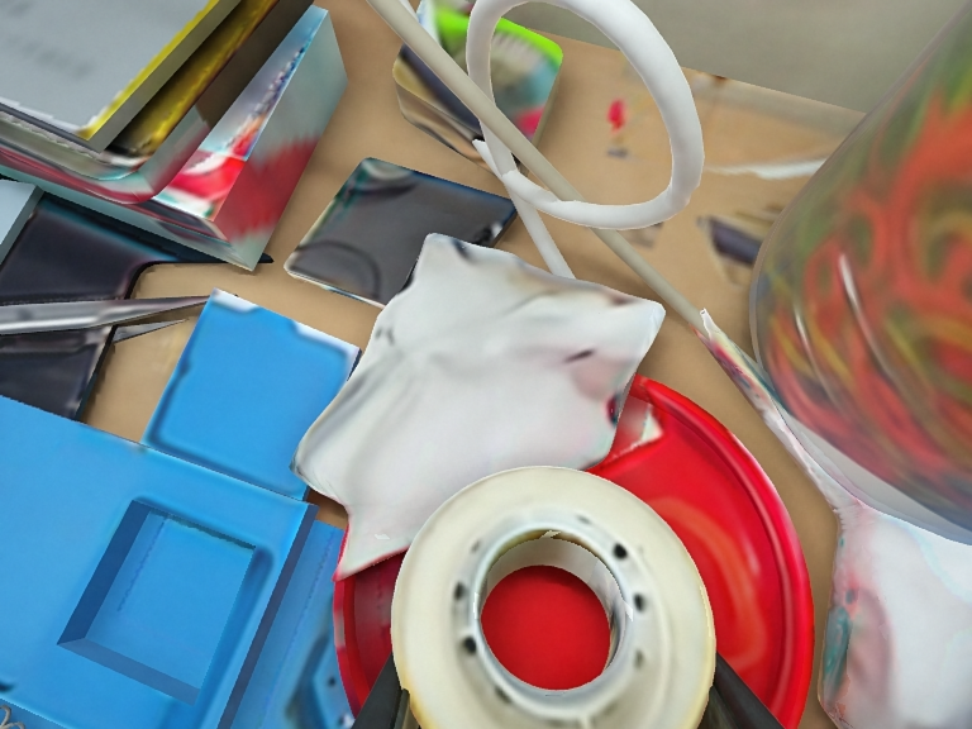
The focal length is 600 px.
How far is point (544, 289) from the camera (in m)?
0.136
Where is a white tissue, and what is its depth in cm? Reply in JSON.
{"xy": [465, 337], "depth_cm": 13.1}
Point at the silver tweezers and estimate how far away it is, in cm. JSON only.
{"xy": [79, 314], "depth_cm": 15.1}
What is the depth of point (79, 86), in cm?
12.5
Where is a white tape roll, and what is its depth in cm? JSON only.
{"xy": [637, 600], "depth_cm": 10.0}
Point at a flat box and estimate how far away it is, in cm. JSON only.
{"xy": [290, 95], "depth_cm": 14.9}
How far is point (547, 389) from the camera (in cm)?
13.1
